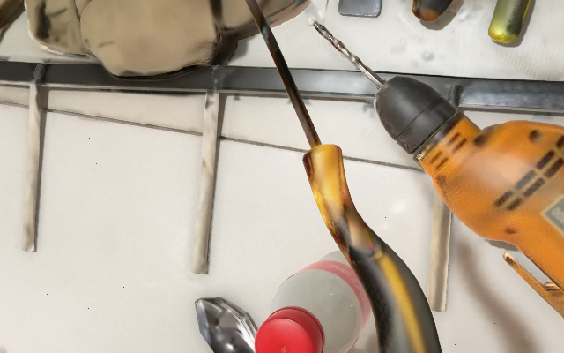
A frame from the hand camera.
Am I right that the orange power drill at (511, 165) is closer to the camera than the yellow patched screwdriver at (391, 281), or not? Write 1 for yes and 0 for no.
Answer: 0
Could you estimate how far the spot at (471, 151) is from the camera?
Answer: 33.7 centimetres
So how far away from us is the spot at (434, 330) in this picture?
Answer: 17.3 centimetres
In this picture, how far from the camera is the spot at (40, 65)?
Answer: 47.6 centimetres
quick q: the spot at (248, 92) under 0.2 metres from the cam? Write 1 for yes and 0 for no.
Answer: 0
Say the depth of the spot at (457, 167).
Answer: 34.0 centimetres
